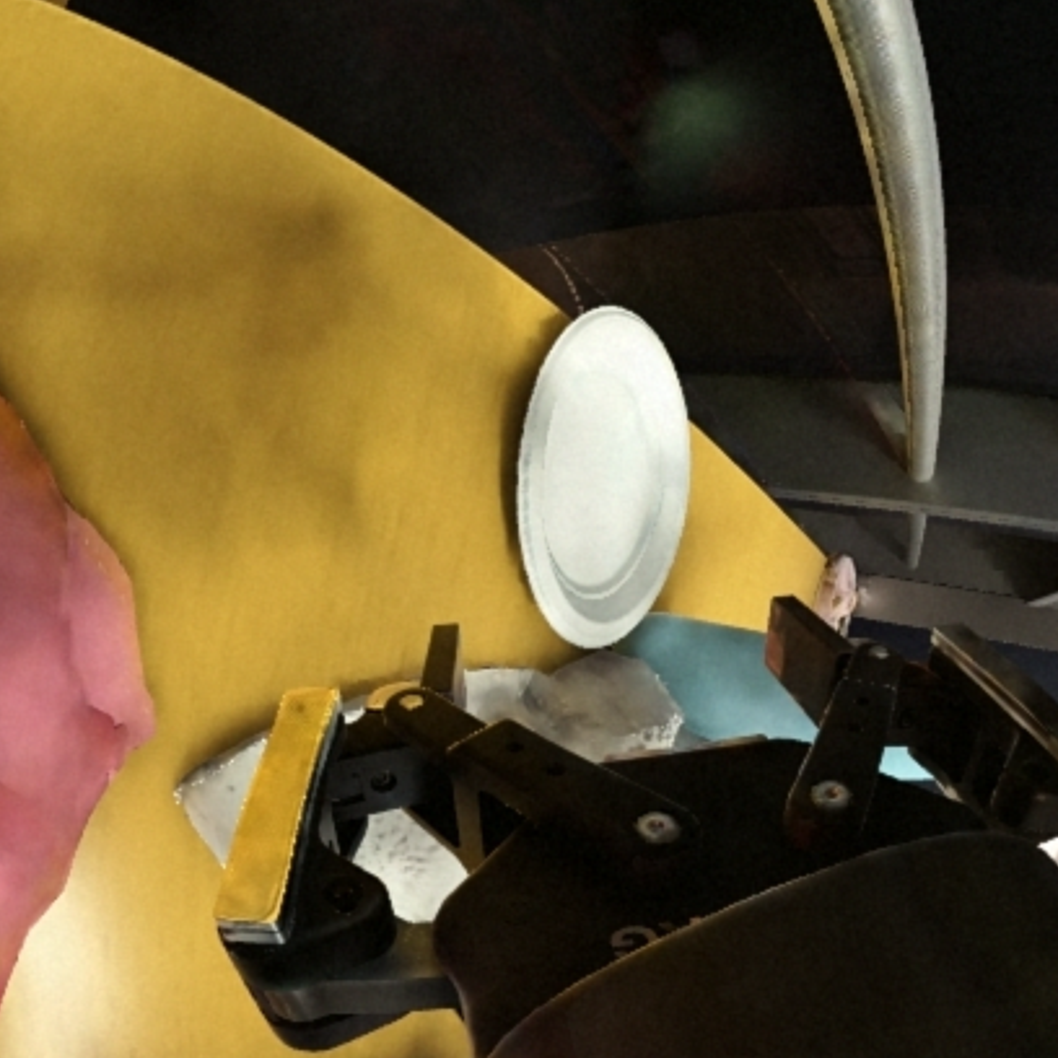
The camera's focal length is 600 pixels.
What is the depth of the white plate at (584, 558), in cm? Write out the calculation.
Real size ≈ 16.8 cm
Opposite edges: (602, 305), (602, 645)
Size in pixels = 645 − 305 = 340 px
Depth = focal length × real size / size in pixels = 600 × 16.8 / 340 = 29.6 cm
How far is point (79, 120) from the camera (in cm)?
10.4
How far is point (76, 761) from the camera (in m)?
0.118
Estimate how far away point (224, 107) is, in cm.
13.3
